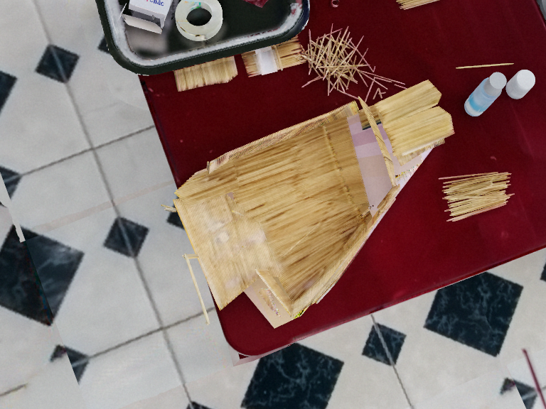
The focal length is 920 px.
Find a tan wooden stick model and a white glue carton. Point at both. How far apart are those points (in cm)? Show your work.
Tan wooden stick model: at (239, 214), depth ≈ 89.2 cm
White glue carton: at (143, 7), depth ≈ 94.3 cm
Offset in the image plane ≈ 23.4 cm
Depth offset = 94.3 - 89.2 = 5.1 cm
Distance = sqrt(offset in the image plane^2 + depth offset^2) = sqrt(23.4^2 + 5.1^2) = 23.9 cm
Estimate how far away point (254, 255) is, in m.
0.906
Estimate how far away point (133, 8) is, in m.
0.949
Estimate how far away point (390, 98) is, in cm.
90.5
